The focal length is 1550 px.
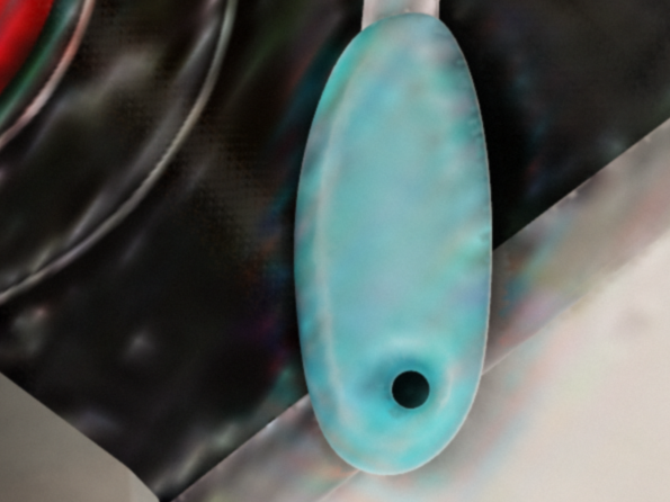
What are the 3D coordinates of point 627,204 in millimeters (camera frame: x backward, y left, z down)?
(-165, -31, -5)

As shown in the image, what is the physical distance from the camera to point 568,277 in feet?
0.537

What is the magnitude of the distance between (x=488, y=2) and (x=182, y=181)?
38 millimetres

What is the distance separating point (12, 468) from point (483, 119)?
0.113m

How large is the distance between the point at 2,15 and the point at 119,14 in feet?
0.042

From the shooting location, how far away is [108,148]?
0.167m

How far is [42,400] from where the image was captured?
0.527ft

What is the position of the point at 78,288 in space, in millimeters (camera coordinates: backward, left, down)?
(-163, 27, 4)

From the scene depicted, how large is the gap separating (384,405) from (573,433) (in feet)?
0.077

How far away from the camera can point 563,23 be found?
0.559 ft

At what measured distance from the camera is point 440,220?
15.4 cm

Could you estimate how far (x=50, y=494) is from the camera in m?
0.068

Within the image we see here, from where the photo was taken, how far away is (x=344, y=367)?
153mm

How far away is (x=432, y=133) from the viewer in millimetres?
155

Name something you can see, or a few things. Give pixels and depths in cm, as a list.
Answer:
- spatula (396,91): 15.6 cm
